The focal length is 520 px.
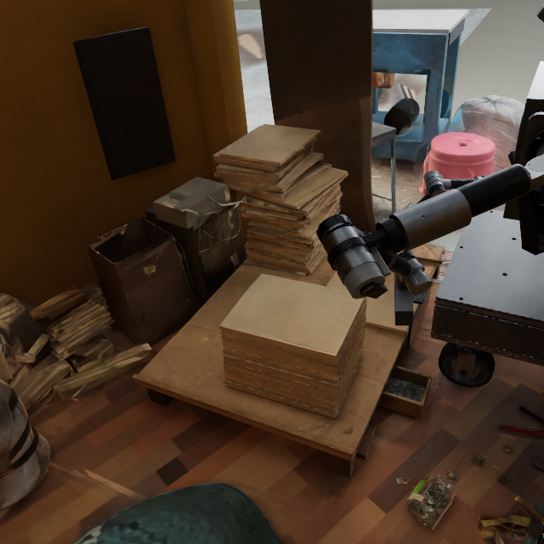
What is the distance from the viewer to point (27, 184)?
1677mm

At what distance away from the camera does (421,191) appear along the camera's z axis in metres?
2.829

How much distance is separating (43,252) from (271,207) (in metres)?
0.808

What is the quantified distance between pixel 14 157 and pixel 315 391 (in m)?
1.173

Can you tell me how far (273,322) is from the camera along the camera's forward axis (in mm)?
1327

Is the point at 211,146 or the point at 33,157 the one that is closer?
the point at 33,157

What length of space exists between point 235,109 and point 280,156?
352 mm

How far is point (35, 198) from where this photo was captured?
1714 mm

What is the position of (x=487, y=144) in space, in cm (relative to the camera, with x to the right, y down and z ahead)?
(110.4, -65.1, 264.5)

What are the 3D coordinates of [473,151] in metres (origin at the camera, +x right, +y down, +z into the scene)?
(1.008, -0.603, 2.589)

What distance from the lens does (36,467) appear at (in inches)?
54.26

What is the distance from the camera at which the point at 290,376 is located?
51.67 inches

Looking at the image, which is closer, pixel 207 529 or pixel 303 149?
pixel 207 529

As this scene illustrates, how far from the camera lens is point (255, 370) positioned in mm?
1353

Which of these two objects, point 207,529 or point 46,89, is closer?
point 207,529

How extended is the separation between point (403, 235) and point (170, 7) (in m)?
1.312

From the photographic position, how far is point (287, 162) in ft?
5.955
